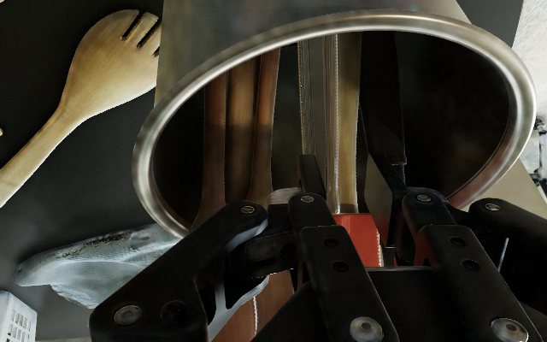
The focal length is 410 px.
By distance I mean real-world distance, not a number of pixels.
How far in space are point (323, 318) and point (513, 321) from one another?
0.110 ft

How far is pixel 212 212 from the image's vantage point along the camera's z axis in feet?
0.553

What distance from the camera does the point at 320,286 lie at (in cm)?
8.4

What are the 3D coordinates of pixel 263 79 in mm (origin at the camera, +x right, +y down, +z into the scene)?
(-4, -42, 188)

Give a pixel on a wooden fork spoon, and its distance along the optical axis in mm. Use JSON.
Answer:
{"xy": [120, 76], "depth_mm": 290}

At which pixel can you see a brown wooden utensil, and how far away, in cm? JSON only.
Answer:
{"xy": [266, 90], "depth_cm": 18.8}

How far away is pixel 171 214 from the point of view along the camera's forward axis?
0.167 m

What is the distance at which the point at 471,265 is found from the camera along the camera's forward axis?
0.294 ft

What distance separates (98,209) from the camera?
44.7cm

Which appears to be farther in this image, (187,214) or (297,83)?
(297,83)

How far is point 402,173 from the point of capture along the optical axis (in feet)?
0.641

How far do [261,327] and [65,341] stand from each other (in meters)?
1.350

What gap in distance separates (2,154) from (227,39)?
32.9 centimetres

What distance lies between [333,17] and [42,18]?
0.235m

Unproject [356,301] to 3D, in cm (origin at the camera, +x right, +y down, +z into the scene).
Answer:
(1.6, 2.5, 7.9)

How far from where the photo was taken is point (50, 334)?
2.563ft

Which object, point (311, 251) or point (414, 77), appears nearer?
point (311, 251)

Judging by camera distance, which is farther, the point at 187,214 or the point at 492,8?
the point at 492,8

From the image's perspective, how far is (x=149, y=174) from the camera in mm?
141
